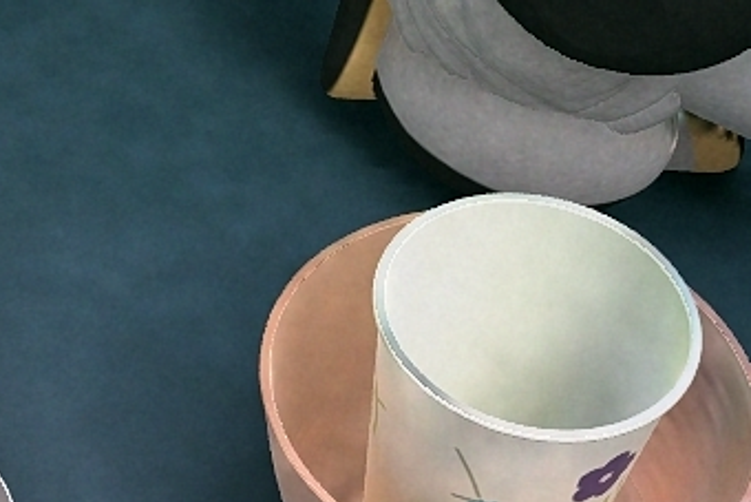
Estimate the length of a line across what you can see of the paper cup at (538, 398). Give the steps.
Physical span ≈ 6.9 cm
Opposite edges: (373, 315), (642, 450)
Span in pixels = sqrt((642 - 373)^2 + (450 - 315)^2) = 301 px
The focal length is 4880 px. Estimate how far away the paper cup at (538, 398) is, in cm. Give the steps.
Depth = focal length * physical span / span in pixels = 4880 * 6.9 / 301 = 111.9 cm
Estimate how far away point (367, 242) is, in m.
1.163
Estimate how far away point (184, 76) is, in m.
1.275
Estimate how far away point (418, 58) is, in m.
1.233
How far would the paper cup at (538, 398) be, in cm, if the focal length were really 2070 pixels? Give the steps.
Depth = focal length * physical span / span in pixels = 2070 * 6.9 / 301 = 47.5 cm
